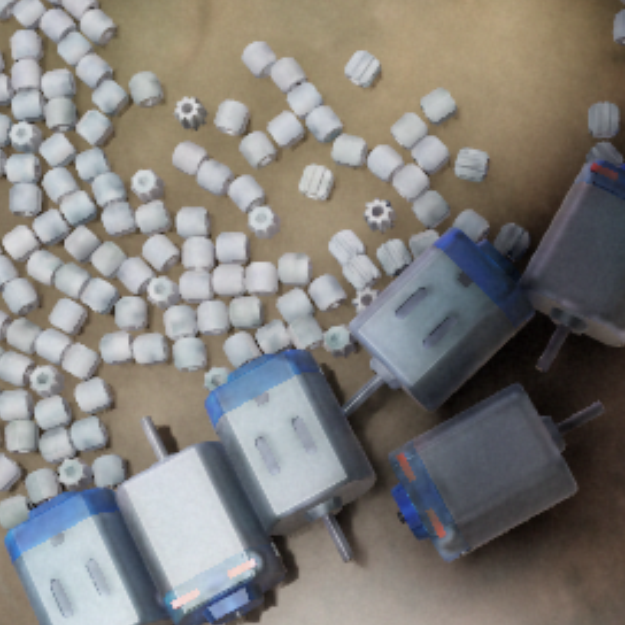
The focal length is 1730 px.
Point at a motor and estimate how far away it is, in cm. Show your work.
Location: (286, 458)
Endpoints: (248, 360), (349, 561)
Apparent size = √((349 − 248)² + (561 − 360)²) = 225 px
Physical size ≈ 3.6 cm
Distance from the camera = focal length × physical size / apparent size = 1730 × 3.6 / 225 = 27.7 cm
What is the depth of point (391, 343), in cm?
27.2
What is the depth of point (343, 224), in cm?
29.4
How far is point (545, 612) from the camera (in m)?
0.27
